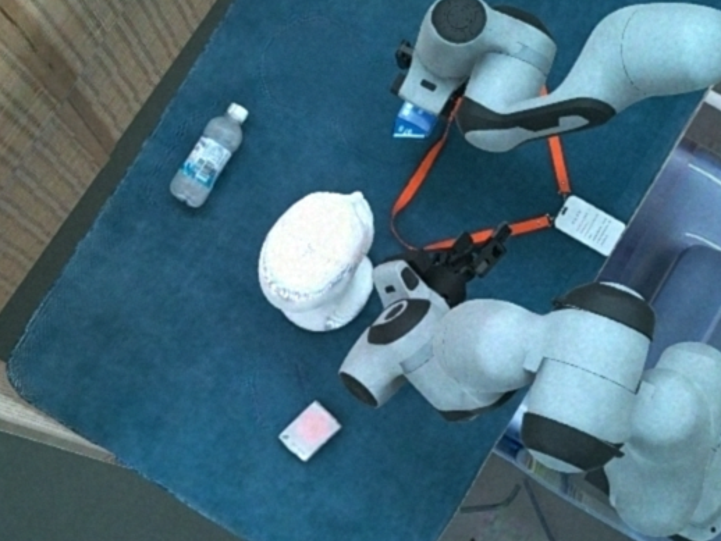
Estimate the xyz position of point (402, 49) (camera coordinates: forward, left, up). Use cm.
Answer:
(240.2, -6.0, 31.4)

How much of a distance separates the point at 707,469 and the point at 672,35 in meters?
0.565

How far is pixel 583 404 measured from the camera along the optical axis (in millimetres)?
1840

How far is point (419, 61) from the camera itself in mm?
2292

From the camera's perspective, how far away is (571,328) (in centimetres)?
186.9

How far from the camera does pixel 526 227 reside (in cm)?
258.2

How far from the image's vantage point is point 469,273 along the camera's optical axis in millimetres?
2367

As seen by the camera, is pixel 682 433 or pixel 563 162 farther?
pixel 563 162

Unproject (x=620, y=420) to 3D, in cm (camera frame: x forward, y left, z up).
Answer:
(186.3, -28.8, -16.7)

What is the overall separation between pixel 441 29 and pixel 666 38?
33.4cm

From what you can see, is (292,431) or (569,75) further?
(292,431)

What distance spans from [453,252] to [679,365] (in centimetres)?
44.7

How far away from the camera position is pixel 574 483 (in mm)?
2903

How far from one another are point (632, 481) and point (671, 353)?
6.99 inches

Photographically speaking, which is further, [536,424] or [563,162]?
[563,162]

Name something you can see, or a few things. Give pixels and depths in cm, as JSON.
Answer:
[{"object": "orange lanyard", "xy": [422, 170], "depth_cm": 260.5}, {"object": "white badge", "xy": [604, 227], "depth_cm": 257.1}, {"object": "clear plastic water bottle", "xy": [219, 138], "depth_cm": 258.2}, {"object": "white tissue pack", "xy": [316, 420], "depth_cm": 253.6}]

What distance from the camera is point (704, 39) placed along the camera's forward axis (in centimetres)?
192.2

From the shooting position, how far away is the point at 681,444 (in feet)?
6.241
